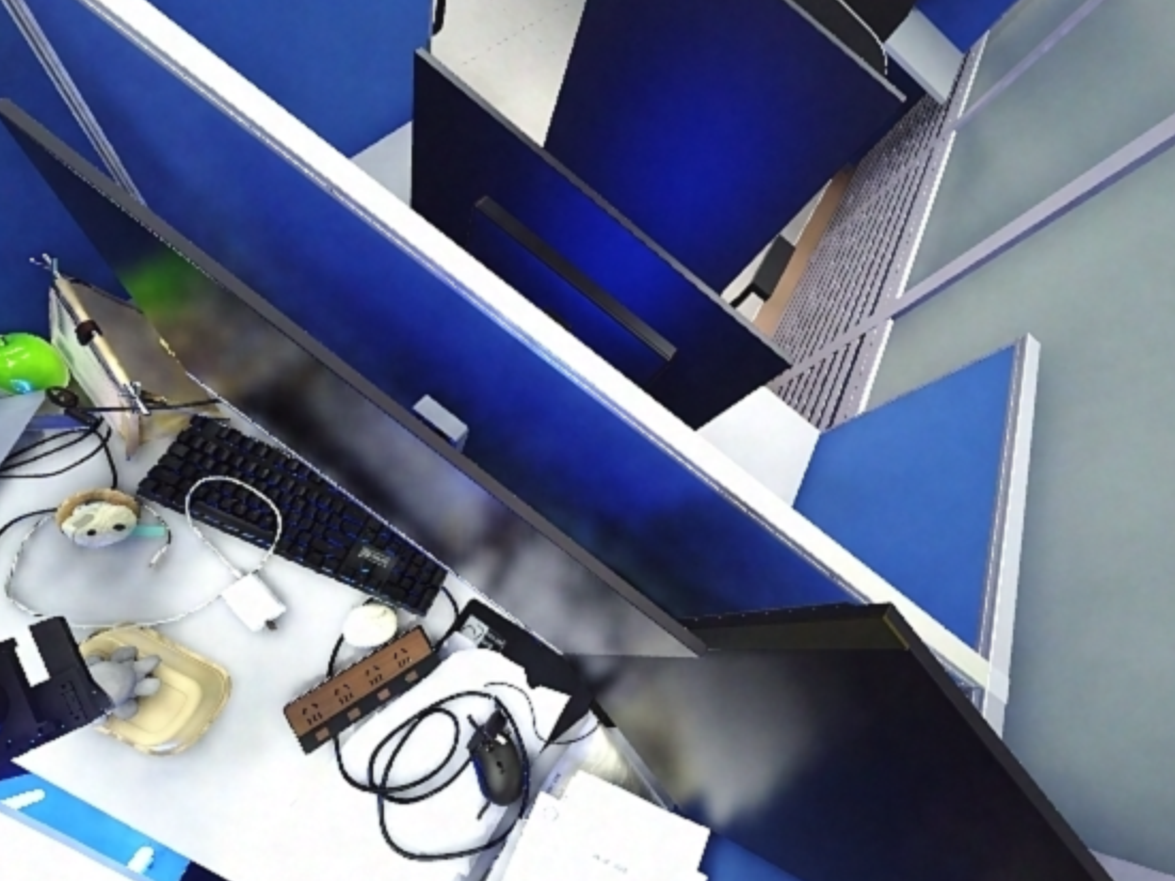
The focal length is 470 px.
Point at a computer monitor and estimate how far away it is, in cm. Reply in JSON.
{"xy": [436, 513], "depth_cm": 46.8}
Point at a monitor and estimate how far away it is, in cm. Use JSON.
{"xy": [832, 719], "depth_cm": 33.6}
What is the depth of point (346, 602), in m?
0.72
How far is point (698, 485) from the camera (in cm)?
50.2
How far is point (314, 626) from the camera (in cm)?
69.5
